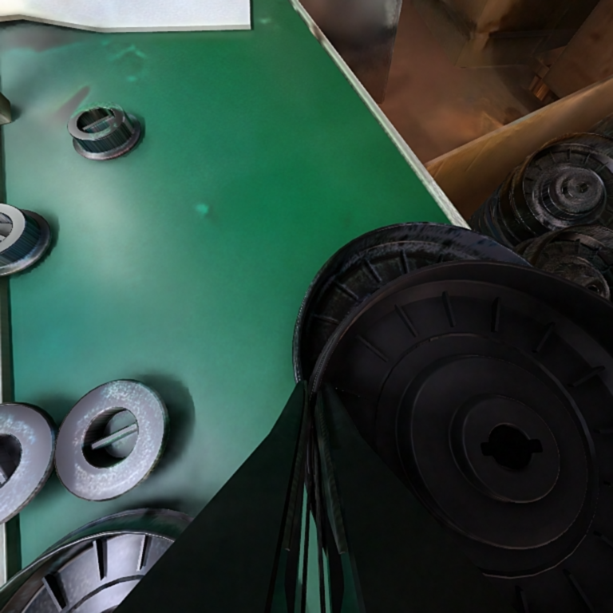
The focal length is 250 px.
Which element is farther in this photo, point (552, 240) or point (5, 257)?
point (552, 240)

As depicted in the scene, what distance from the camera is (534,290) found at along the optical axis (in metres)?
0.108

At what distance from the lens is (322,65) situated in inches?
10.06

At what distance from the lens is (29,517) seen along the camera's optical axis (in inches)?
5.29

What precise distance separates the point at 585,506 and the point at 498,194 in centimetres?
36.8

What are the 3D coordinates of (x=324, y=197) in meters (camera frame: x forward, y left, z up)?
(0.202, -0.015, 0.088)

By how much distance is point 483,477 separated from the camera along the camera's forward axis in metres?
0.080

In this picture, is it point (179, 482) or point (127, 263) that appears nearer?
point (179, 482)

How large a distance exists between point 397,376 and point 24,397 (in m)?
0.220

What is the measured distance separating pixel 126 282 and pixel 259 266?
9.5 cm

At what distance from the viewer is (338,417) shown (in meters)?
0.069

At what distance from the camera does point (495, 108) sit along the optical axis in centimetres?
127.9

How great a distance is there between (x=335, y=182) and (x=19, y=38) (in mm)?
397

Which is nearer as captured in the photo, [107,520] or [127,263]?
[107,520]

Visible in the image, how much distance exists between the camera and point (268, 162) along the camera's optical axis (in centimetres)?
21.4

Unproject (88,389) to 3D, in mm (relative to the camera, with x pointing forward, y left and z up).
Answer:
(155, 136, -52)

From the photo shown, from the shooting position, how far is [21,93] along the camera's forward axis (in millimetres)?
245
